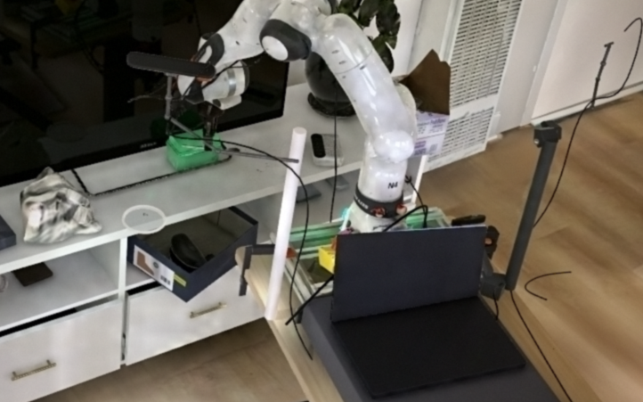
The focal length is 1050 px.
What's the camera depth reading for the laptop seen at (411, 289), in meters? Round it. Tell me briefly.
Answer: That's 2.4 meters.
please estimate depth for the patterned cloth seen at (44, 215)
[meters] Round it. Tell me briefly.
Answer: Around 2.7 meters.
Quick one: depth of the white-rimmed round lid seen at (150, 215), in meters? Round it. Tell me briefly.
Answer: 2.9 meters.
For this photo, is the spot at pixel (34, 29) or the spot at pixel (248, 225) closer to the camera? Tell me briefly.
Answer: The spot at pixel (34, 29), it seems.
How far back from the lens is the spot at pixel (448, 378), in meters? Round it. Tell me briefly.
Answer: Looks like 2.2 meters.
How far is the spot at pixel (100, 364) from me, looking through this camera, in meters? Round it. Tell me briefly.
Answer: Roughly 3.0 meters.
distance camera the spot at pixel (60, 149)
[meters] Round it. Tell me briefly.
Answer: It's about 2.9 meters away.
